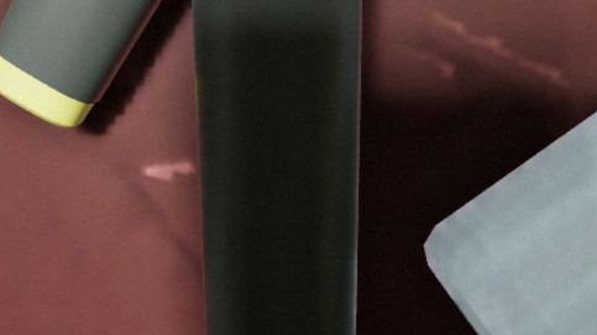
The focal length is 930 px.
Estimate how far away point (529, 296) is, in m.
0.080
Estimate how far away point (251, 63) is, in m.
0.077
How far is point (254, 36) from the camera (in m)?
0.076
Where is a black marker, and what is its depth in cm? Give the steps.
Pixel: (267, 266)
Opposite edges: (202, 267), (357, 267)
Size in the image = 357 - 202 = 155 px
Actual size ≈ 1.5 cm
Distance from the camera = focal length × actual size / size in the image = 930 × 1.5 / 155 = 9.0 cm
